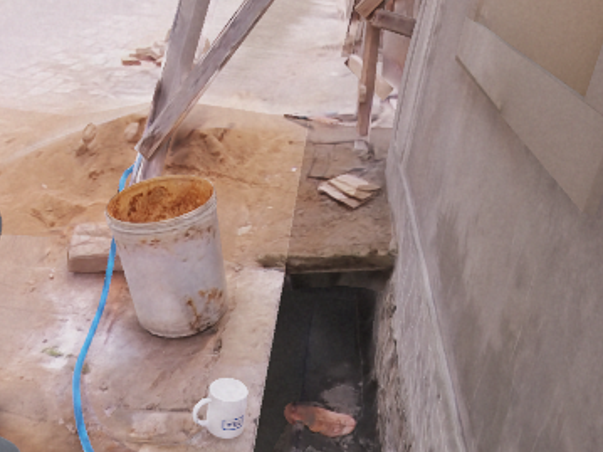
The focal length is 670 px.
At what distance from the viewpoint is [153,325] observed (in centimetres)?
184.0

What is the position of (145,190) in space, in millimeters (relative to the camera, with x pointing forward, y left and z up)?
(1918, 460, 103)

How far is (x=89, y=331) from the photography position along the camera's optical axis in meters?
1.806

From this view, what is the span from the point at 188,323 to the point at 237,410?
0.433 m

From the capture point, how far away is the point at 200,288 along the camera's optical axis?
1.798 m

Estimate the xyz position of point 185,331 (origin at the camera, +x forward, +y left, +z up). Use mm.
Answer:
(1839, 325, -292)

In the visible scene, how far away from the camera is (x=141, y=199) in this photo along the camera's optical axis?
192.0 centimetres

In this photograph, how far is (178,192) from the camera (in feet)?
6.376

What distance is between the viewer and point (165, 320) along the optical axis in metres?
1.814

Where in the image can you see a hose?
(93, 330)

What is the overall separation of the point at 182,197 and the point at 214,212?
0.207 m

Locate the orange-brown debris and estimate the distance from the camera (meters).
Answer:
(338, 417), 2.131 meters

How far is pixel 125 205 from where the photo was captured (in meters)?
1.879

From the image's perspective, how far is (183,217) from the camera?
5.514 feet

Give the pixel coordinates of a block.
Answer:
[79,257]

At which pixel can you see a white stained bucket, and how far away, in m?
[158, 246], 1.686 m
